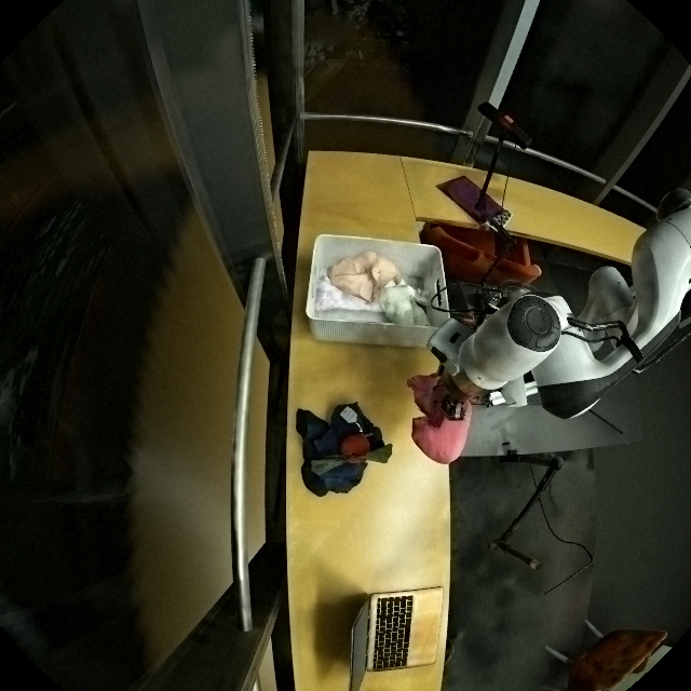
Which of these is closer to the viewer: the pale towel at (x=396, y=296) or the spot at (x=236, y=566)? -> Going with the spot at (x=236, y=566).
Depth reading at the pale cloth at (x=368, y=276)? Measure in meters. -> Its depth is about 0.934 meters.
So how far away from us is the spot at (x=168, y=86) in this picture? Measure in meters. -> Roughly 0.325 meters from the viewpoint.
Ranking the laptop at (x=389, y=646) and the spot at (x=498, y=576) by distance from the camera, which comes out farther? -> The spot at (x=498, y=576), it's more distant.
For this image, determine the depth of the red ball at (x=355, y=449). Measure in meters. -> It's about 0.721 meters away.
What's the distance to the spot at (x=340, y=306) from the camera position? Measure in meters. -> The depth is 0.942 meters.
